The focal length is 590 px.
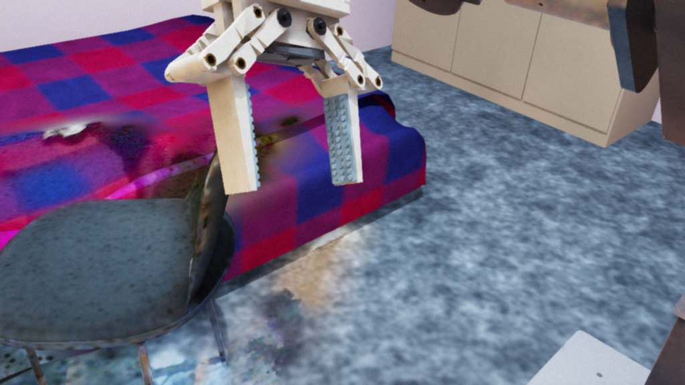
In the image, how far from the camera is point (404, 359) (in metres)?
1.569

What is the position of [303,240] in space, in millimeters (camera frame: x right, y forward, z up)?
(-122, 1839, -152)

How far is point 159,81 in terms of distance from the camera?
2.163 metres

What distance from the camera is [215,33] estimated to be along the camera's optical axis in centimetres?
31.3

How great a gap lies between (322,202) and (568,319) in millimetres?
807

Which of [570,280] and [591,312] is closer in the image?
[591,312]

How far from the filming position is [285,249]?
1.801 meters

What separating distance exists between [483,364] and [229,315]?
2.332 feet

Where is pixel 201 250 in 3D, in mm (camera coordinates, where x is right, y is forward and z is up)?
(-242, 1012, -99)

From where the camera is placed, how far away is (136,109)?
75.19 inches

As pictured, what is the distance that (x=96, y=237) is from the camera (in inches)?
49.14

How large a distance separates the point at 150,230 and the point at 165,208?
3.36 inches

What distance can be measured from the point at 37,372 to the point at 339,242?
101.1 centimetres

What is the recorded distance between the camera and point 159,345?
1564mm

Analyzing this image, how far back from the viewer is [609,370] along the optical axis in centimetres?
119.8

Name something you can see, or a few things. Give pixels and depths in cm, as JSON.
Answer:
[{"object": "dark chair", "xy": [63, 301], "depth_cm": 108.1}]

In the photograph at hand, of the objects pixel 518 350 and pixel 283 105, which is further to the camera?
pixel 283 105

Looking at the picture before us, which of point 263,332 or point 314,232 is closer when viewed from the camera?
point 263,332
